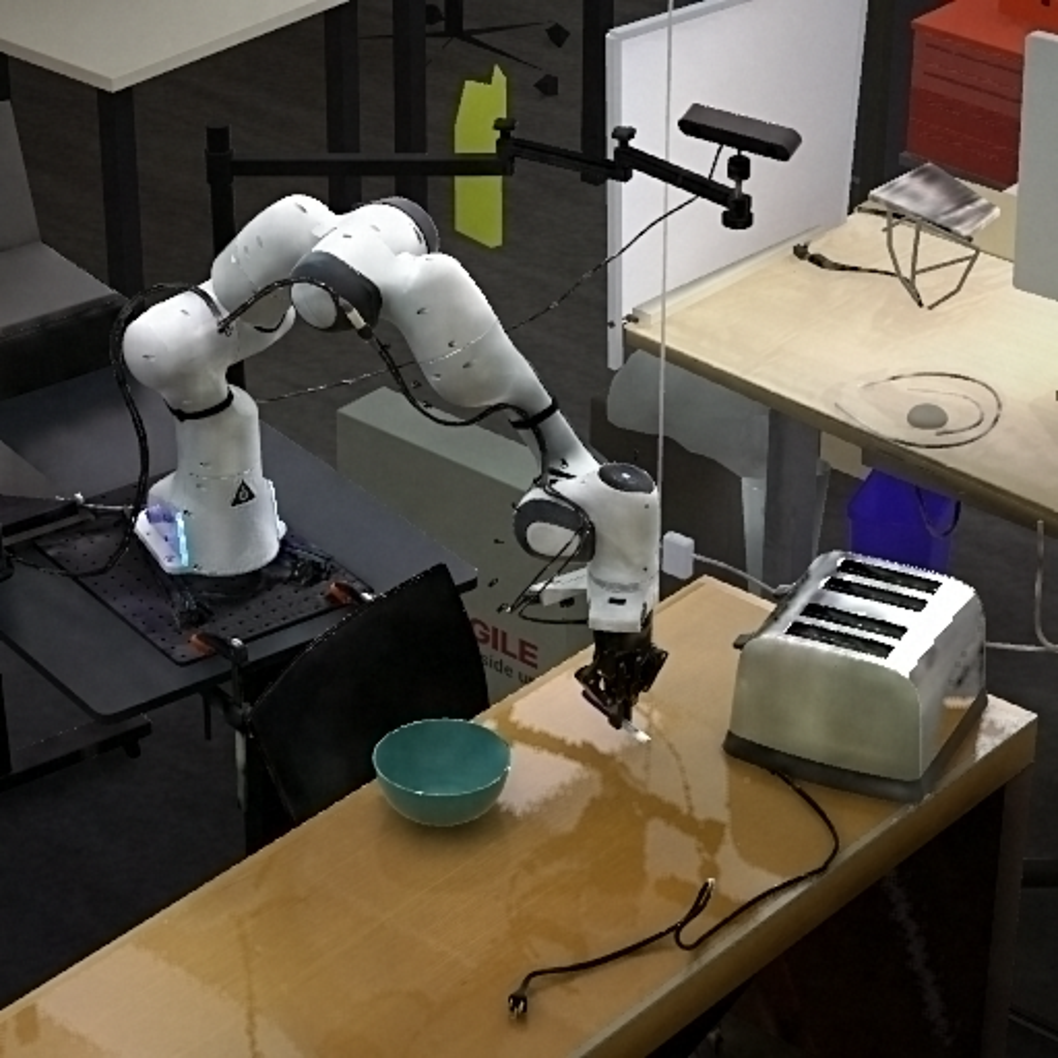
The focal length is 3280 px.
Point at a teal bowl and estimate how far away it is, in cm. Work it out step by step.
Pixel: (426, 780)
Edges: (376, 772), (507, 772)
Span in pixels = 507 - 376 = 131 px
Physical span ≈ 16.0 cm
Distance from the camera = focal length · physical span / span in pixels = 3280 · 16.0 / 131 = 400.6 cm
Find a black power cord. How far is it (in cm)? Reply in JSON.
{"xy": [517, 1003], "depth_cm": 368.8}
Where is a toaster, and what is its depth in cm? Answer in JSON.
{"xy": [829, 662], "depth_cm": 403.5}
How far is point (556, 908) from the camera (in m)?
3.873
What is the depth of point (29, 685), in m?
5.781
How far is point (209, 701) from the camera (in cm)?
429.2
